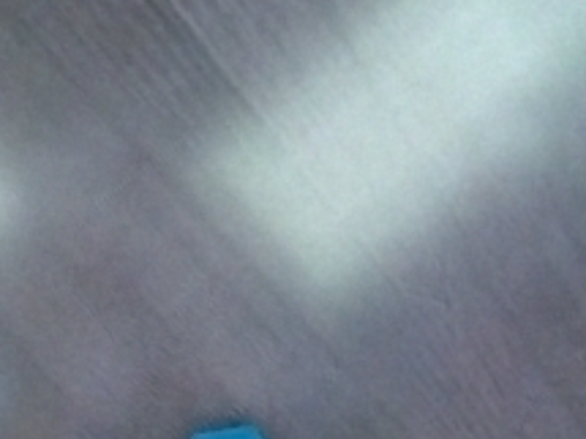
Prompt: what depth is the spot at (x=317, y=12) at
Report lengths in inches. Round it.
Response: The depth is 8 in.

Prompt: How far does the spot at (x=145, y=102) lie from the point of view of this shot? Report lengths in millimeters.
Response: That's 190 mm.

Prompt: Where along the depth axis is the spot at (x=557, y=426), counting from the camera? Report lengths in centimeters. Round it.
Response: Roughly 28 cm.

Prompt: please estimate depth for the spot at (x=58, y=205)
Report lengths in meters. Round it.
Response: 0.19 m.

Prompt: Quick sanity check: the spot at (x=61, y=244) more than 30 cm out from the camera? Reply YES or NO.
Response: NO.

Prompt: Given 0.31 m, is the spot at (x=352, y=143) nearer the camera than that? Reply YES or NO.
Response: YES.

